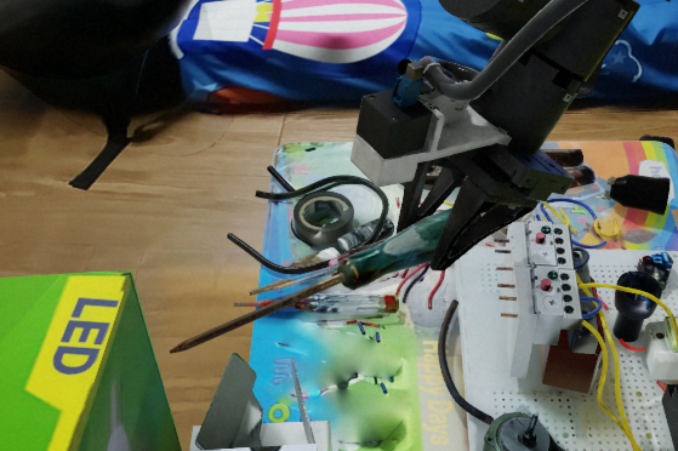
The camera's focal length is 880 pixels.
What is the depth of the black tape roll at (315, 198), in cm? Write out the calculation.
Physical size: about 5.3 cm
Opposite edges: (293, 218), (353, 218)
Size in pixels = 353 - 293 = 60 px
Depth = focal length * physical size / size in pixels = 880 * 5.3 / 60 = 77.7 cm
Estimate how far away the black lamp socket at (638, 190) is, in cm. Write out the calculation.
Physical size: about 5.4 cm
Opposite edges: (607, 183), (668, 197)
Size in pixels = sqrt((668 - 607)^2 + (197 - 183)^2) = 63 px
Depth = focal length * physical size / size in pixels = 880 * 5.4 / 63 = 75.4 cm
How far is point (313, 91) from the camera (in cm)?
139.6
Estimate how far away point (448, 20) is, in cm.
137.7
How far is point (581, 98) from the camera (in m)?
1.402
